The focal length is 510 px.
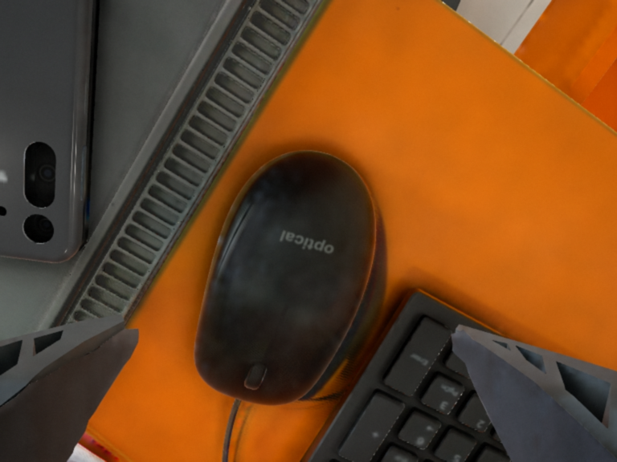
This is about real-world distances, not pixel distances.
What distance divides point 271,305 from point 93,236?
0.270ft

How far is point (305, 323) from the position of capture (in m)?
0.185

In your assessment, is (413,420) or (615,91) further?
(615,91)

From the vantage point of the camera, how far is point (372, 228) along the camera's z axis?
7.75 inches

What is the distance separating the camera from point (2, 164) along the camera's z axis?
0.185 meters

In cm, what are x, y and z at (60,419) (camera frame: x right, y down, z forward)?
(-4.4, 3.4, 9.0)

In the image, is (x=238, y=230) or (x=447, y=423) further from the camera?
(x=447, y=423)

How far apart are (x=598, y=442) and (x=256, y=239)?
130mm

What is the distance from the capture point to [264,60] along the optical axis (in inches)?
7.68

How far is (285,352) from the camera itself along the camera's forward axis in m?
0.190

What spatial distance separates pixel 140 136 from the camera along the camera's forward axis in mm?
200

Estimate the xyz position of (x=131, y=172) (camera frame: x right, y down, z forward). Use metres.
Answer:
(-0.070, -0.023, 0.201)

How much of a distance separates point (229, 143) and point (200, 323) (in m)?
0.073

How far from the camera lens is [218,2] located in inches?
7.46

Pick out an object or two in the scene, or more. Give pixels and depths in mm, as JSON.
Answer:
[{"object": "black computer mouse", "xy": [299, 245], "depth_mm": 182}]

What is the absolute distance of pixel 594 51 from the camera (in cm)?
23.5

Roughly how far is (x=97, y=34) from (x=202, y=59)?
0.039 metres

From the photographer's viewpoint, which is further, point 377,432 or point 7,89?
point 377,432
